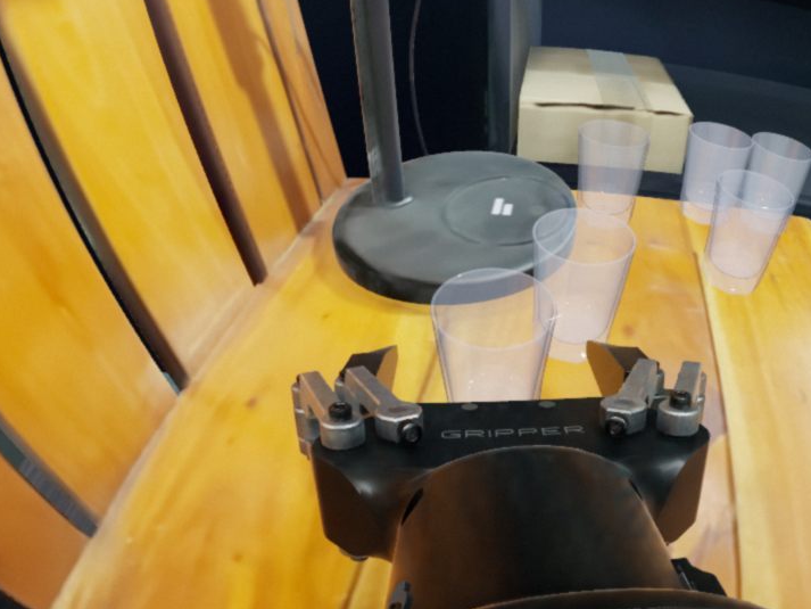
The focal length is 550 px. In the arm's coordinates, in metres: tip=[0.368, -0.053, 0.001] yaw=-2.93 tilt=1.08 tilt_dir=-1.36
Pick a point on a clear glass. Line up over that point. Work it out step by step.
Clear glass: at (601, 149)
Going straight down, the gripper lands at: (490, 399)
Gap right in the picture ≈ 0.082 m
Gap up in the picture ≈ 0.161 m
Picture right, in the arm's axes = (cos(yaw), sin(yaw)) = (cos(-2.93), sin(-2.93)) = (-0.978, -0.210)
Picture up, in the arm's axes = (-sin(yaw), cos(yaw)) = (0.210, -0.978)
Move = gap right × picture right + gap up × picture up = 0.082 × (-0.978, -0.210) + 0.161 × (0.210, -0.978) = (-0.046, -0.175) m
Target = tip + move = (0.368, -0.053) + (-0.046, -0.175) = (0.322, -0.228) m
Distance to move = √((-0.046)² + (-0.175)²) = 0.181 m
Lined up before moving (within 0.02 m)? 0.181 ≥ 0.02, so no
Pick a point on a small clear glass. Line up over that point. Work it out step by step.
Small clear glass: at (474, 331)
Going straight down, the gripper lands at: (490, 399)
Gap right in the picture ≈ -0.006 m
Gap up in the picture ≈ 0.020 m
Picture right, in the arm's axes = (cos(yaw), sin(yaw)) = (cos(-2.93), sin(-2.93)) = (-0.978, -0.210)
Picture up, in the arm's axes = (-sin(yaw), cos(yaw)) = (0.210, -0.978)
Move = gap right × picture right + gap up × picture up = -0.006 × (-0.978, -0.210) + 0.020 × (0.210, -0.978) = (0.010, -0.018) m
Target = tip + move = (0.368, -0.053) + (0.010, -0.018) = (0.378, -0.071) m
Distance to move = √(0.010² + (-0.018)²) = 0.021 m
Lined up before moving (within 0.02 m)? 0.021 ≥ 0.02, so no
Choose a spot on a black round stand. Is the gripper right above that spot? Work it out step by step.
Black round stand: at (438, 230)
Going straight down, the gripper lands at: (490, 399)
Gap right in the picture ≈ -0.027 m
Gap up in the picture ≈ 0.128 m
Picture right, in the arm's axes = (cos(yaw), sin(yaw)) = (cos(-2.93), sin(-2.93)) = (-0.978, -0.210)
Picture up, in the arm's axes = (-sin(yaw), cos(yaw)) = (0.210, -0.978)
Move = gap right × picture right + gap up × picture up = -0.027 × (-0.978, -0.210) + 0.128 × (0.210, -0.978) = (0.053, -0.120) m
Target = tip + move = (0.368, -0.053) + (0.053, -0.120) = (0.421, -0.173) m
Distance to move = √(0.053² + (-0.120)²) = 0.131 m
Lined up (within 0.02 m)? 0.131 ≥ 0.02, so no
